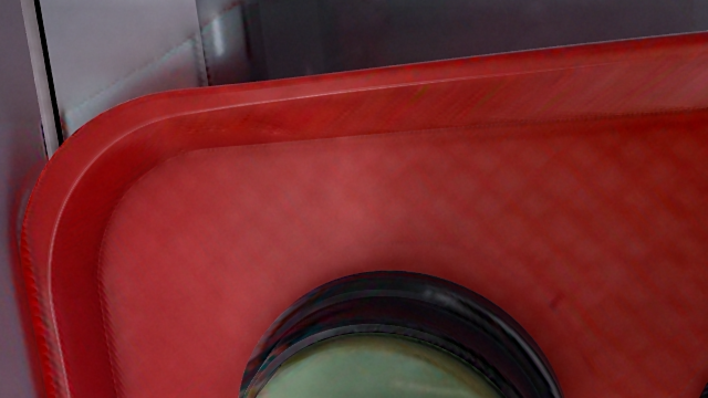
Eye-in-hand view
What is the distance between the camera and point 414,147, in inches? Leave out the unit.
6.9
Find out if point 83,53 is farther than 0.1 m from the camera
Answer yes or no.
Yes.
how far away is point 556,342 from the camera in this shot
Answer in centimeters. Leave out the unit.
17.9
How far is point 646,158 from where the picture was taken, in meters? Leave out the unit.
0.164
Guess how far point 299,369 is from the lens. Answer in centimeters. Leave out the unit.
16.2
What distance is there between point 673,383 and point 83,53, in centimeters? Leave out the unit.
18.1
